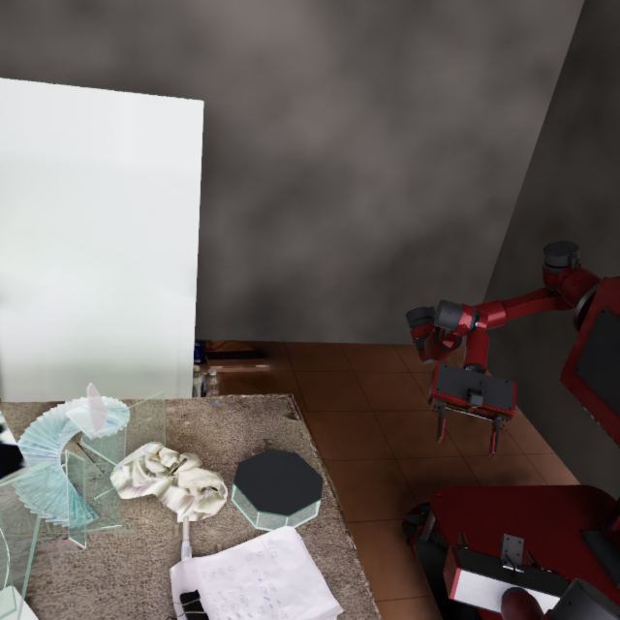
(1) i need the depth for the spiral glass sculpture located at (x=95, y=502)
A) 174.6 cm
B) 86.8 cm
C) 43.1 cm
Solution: B)
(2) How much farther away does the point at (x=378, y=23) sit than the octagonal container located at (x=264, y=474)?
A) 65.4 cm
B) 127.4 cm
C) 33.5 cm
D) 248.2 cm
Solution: B)
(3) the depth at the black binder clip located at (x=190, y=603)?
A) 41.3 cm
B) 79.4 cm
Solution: B)
